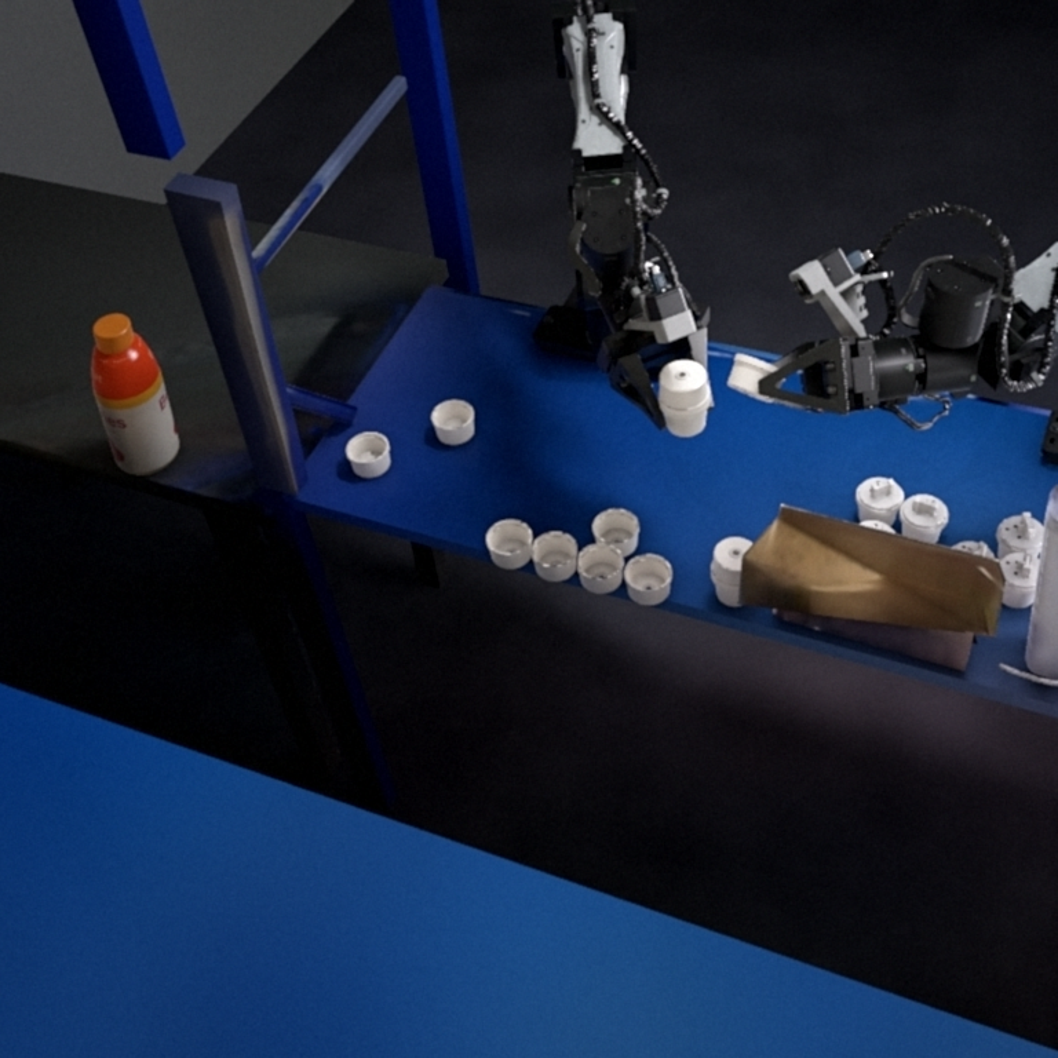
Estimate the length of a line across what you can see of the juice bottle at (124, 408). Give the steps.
Actual size ≈ 7.9 cm
Endpoints: (100, 415), (167, 396)
Size in the image = sqrt((167 - 100)^2 + (415 - 396)^2) = 70 px
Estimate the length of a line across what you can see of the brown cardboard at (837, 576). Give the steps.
Actual size ≈ 24.8 cm
Endpoints: (744, 552), (998, 619)
Size in the image = sqrt((998 - 744)^2 + (619 - 552)^2) = 263 px
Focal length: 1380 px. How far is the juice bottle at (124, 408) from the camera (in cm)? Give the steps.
Depth = focal length * actual size / size in the image = 1380 * 7.9 / 70 = 155.7 cm
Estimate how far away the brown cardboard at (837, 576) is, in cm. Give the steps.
Depth = focal length * actual size / size in the image = 1380 * 24.8 / 263 = 130.1 cm
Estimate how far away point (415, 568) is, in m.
2.488
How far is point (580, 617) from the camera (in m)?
2.380
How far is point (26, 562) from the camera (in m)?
2.585
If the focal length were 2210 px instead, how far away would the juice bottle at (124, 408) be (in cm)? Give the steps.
Depth = focal length * actual size / size in the image = 2210 * 7.9 / 70 = 249.4 cm
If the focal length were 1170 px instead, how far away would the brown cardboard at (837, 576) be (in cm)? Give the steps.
Depth = focal length * actual size / size in the image = 1170 * 24.8 / 263 = 110.3 cm
